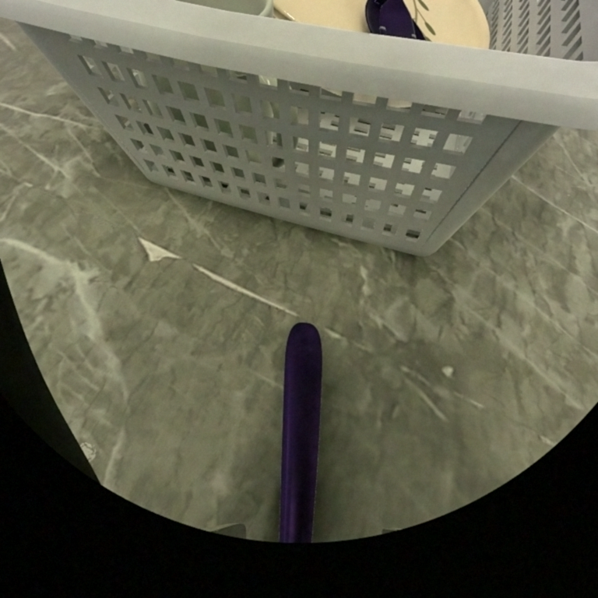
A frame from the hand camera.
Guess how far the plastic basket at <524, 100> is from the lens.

Close to 9.9 centimetres.

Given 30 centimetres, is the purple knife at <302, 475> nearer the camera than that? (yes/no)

Yes.

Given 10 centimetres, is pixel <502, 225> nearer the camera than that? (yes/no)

No.

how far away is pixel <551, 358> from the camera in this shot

18.8 centimetres.

